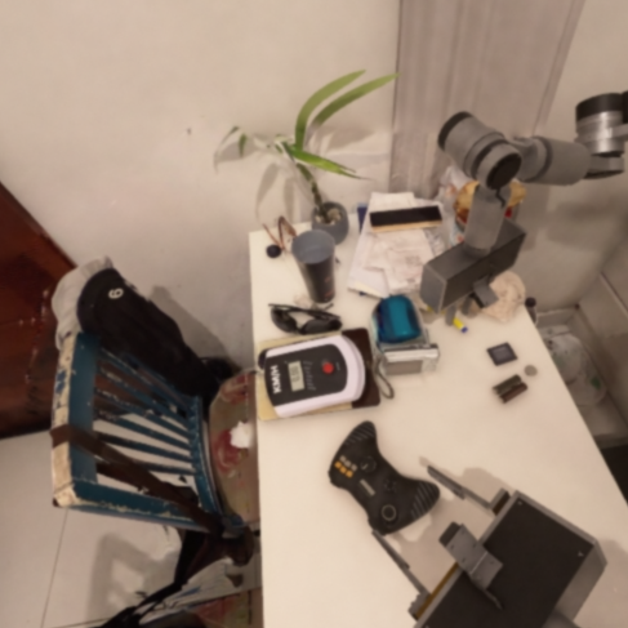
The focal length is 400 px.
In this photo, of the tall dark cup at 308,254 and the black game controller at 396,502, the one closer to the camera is the black game controller.
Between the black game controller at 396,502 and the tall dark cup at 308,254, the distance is 43.4 cm.
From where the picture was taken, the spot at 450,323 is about 70.3 cm away.
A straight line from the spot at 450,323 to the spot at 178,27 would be 64.1 cm long.
